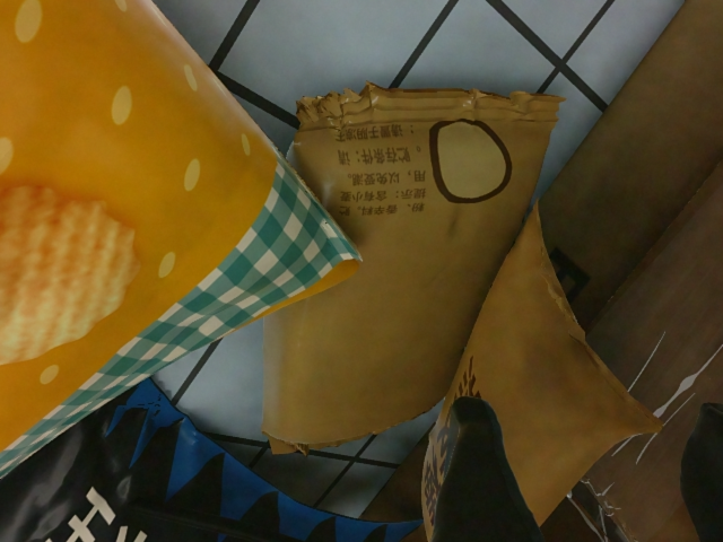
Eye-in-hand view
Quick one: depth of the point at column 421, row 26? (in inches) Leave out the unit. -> 6.0
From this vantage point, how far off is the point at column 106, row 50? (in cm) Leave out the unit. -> 8.3
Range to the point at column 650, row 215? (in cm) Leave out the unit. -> 17.2
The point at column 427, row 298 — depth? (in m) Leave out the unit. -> 0.165
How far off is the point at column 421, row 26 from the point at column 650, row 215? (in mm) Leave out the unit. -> 75
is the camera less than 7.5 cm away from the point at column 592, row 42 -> no
